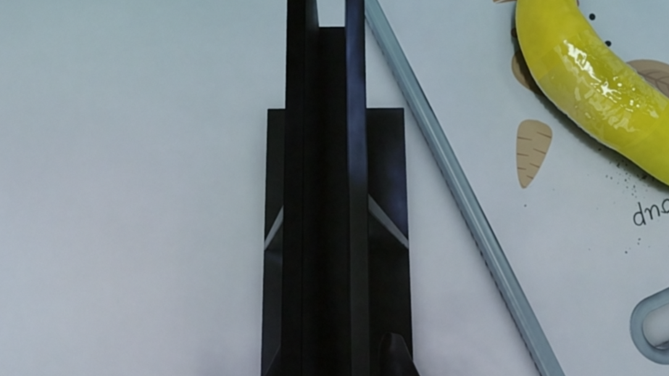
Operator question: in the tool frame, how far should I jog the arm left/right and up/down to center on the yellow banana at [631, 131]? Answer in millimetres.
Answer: right: 166; up: 27
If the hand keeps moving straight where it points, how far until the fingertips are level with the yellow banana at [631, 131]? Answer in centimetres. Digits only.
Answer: 13.2
